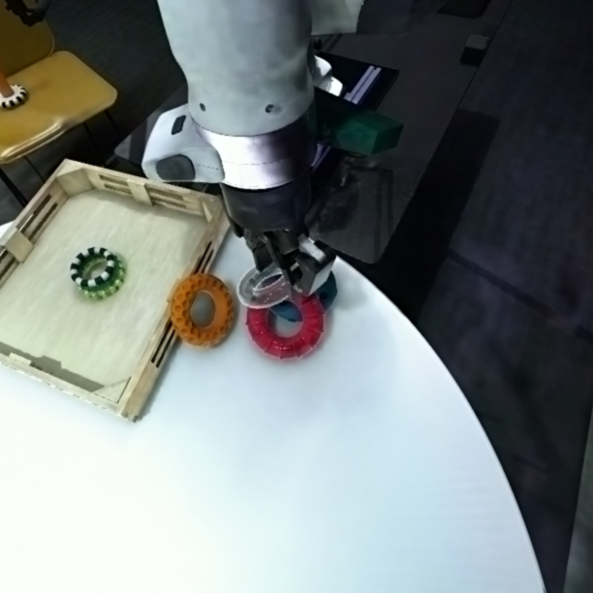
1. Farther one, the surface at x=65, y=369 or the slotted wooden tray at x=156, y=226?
the slotted wooden tray at x=156, y=226
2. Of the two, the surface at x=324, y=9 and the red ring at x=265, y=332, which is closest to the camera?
the surface at x=324, y=9
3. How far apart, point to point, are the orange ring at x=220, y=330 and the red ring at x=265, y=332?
5.5cm
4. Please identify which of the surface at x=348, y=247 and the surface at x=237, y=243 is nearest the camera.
the surface at x=237, y=243
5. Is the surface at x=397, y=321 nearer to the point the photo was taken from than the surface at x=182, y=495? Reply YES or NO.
NO
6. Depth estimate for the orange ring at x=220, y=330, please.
49.4cm
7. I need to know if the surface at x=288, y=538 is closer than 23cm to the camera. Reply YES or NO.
NO
